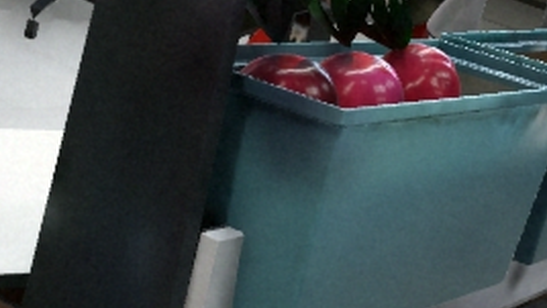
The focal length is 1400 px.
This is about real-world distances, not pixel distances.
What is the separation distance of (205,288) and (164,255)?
0.023 metres

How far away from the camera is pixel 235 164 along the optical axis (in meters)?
0.607

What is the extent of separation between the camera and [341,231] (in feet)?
1.999

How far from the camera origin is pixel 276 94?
580 millimetres

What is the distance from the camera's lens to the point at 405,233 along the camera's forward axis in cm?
66.3

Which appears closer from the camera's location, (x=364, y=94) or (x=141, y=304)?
(x=141, y=304)

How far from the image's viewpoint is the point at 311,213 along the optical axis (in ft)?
1.926

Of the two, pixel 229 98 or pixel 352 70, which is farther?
pixel 352 70

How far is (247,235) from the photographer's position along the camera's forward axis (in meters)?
0.608

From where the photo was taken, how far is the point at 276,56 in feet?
2.087

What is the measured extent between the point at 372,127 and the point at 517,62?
0.234 metres

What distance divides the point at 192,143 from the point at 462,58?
283 millimetres

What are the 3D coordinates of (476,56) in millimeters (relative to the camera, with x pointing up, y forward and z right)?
(57, 813, 118)

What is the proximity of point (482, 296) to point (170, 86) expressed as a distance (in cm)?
35.0

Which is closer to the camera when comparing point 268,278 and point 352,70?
point 268,278

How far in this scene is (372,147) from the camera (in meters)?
0.602

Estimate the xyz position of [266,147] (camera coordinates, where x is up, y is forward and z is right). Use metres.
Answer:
(0.003, 0.596, -0.003)

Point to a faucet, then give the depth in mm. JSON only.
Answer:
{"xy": [460, 11], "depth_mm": 1074}
